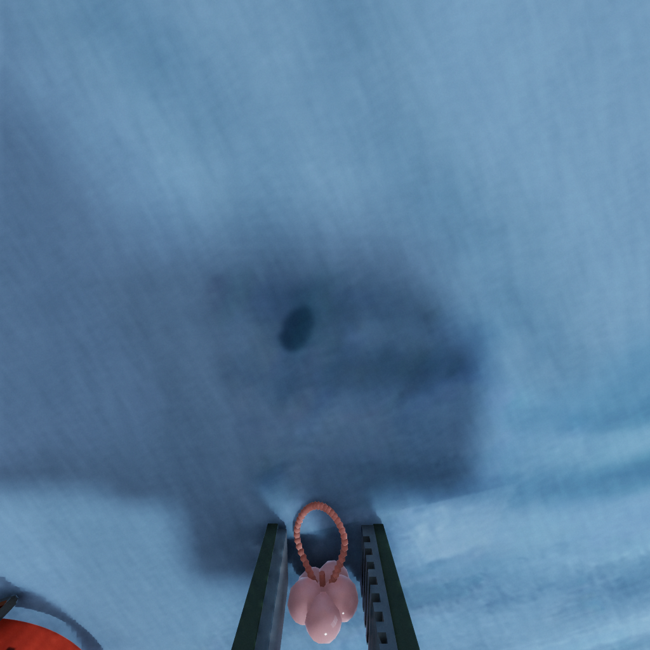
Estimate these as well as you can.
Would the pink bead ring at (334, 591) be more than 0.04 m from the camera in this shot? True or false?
true
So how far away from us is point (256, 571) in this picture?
0.077 m
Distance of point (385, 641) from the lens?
0.063 m
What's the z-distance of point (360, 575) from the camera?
0.093 m
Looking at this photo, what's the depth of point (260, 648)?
0.061 m
